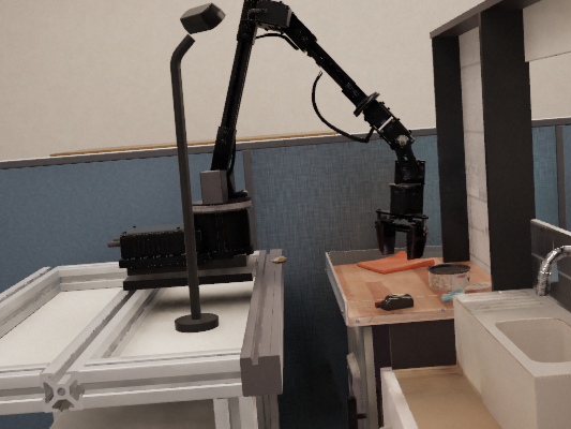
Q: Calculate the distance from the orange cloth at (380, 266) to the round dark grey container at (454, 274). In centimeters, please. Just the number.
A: 22.2
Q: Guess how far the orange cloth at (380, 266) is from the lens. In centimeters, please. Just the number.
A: 142.7
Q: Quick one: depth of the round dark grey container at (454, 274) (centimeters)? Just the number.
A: 122.3
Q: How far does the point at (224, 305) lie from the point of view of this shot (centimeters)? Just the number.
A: 121.3
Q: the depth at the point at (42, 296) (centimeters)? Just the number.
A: 131.5
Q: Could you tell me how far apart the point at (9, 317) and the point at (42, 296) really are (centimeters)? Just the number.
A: 13.6
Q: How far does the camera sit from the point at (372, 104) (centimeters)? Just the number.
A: 116.9
